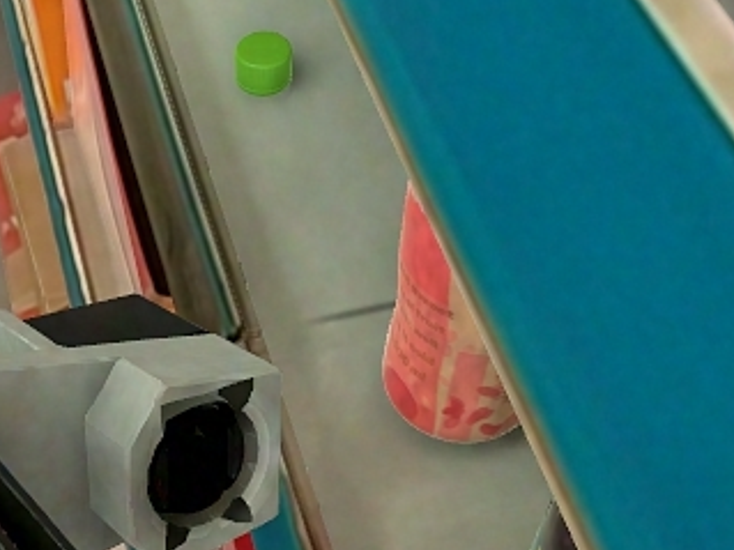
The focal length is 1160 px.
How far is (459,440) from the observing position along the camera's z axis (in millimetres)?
480

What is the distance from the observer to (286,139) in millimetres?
600

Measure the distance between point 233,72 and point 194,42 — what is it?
33 mm

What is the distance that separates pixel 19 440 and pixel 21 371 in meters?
0.012

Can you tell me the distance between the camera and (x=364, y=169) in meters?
0.589

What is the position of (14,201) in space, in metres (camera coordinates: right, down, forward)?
(-0.437, -0.095, 1.428)

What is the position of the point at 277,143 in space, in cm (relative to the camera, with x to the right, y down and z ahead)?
(-4.6, -6.5, 59.8)

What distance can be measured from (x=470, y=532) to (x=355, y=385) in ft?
0.270

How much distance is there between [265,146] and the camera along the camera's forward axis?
59.6 centimetres

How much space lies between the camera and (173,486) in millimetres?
201

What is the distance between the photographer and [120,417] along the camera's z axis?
0.177m

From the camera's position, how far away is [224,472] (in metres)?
0.197

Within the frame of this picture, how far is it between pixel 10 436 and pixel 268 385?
0.042 metres

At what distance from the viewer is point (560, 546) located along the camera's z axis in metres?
0.313

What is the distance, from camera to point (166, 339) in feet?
0.644

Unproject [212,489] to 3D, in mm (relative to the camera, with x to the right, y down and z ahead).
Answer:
(-26, 36, 196)
